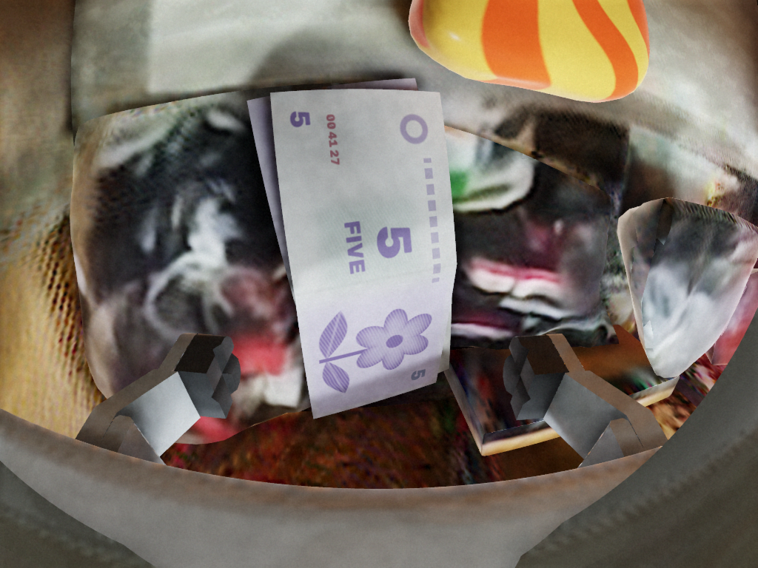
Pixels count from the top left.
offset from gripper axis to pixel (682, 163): 18.9 cm right, 5.1 cm up
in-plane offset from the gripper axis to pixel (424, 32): 1.8 cm right, 8.8 cm up
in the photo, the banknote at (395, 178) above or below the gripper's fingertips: above
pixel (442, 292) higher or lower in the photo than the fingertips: higher
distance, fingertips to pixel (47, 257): 13.6 cm
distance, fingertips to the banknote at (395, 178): 6.2 cm
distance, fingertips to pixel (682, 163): 21.8 cm
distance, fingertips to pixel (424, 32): 10.6 cm
